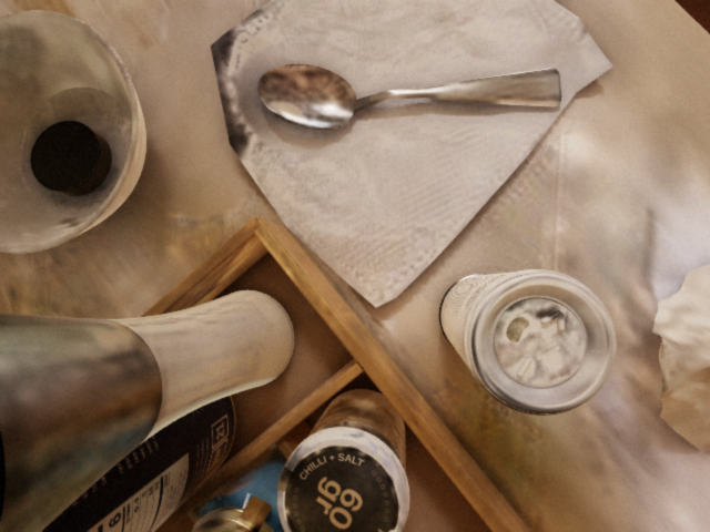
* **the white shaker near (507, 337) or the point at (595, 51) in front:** the white shaker near (507, 337)
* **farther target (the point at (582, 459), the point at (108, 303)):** the point at (108, 303)
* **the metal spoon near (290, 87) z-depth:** 10.1 inches
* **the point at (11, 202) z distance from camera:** 10.5 inches
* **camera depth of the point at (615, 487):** 9.2 inches
